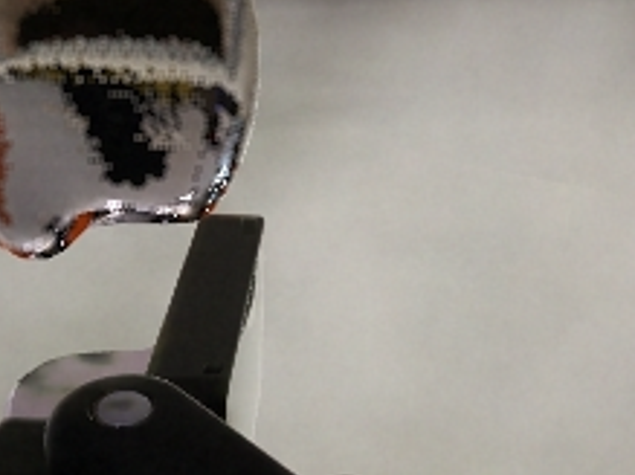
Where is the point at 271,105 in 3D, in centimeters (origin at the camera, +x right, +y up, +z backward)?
(-0.8, 2.2, -24.5)

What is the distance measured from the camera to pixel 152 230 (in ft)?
0.775

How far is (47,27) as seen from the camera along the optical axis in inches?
4.52

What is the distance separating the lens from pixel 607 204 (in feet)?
0.743

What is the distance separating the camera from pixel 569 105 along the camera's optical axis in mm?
236

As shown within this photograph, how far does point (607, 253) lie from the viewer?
8.75 inches

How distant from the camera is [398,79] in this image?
24.4cm

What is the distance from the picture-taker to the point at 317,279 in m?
0.227

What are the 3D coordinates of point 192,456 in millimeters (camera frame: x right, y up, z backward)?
(-9, -16, -107)

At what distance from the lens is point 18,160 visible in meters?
0.113

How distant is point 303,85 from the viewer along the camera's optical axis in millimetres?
246
